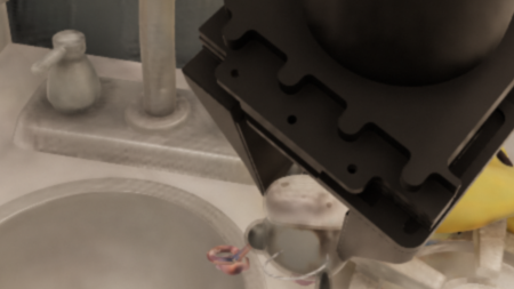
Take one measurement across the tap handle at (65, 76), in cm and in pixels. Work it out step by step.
True size ≈ 4.6 cm
Edges: (52, 37), (77, 112)
Size in the image = √((77 − 52)² + (112 − 37)²) = 79 px
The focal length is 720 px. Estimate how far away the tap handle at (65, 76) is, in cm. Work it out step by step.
Distance = focal length × true size / size in the image = 720 × 4.6 / 79 = 41.9 cm
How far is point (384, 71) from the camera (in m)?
0.175
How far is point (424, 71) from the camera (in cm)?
17.4
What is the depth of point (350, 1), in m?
0.154
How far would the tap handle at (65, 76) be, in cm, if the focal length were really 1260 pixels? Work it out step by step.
Distance = focal length × true size / size in the image = 1260 × 4.6 / 79 = 73.4 cm
